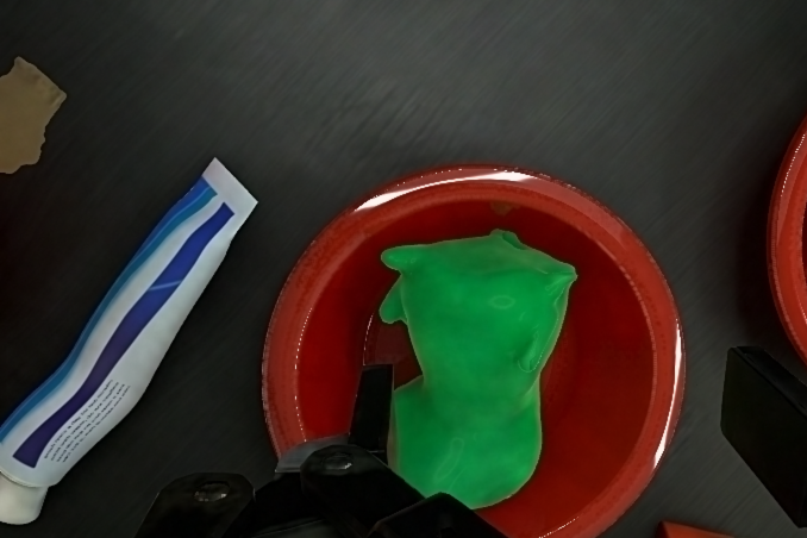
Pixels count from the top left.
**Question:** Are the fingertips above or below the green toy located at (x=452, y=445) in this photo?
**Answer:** Above

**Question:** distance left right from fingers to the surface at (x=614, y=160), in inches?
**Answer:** right by 2.5

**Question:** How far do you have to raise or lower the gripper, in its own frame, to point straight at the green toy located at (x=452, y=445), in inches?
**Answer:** down by 3.0

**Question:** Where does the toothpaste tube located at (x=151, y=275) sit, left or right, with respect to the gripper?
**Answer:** left

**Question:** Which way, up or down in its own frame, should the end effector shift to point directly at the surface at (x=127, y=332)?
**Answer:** down

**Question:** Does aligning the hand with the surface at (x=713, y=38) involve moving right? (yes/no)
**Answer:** Yes

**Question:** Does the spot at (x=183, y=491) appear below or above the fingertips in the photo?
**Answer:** Below

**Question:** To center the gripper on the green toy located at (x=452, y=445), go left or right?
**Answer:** left

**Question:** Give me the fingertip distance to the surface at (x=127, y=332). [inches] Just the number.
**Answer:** 7.9

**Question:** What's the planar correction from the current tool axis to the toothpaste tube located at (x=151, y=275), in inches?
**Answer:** left by 5.4 and down by 0.6

